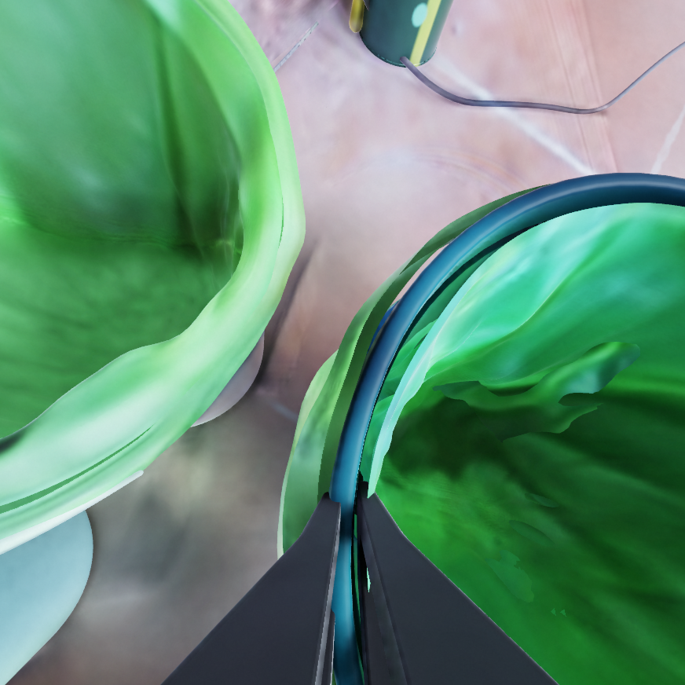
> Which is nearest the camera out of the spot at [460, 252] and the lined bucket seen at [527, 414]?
The spot at [460, 252].
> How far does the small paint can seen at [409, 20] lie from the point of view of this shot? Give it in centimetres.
54.2 centimetres.
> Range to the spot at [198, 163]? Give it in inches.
9.9 inches.
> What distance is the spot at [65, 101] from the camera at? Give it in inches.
9.6 inches.
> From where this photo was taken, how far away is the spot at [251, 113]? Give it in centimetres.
16.7 centimetres.
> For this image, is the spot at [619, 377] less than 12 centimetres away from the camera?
No.
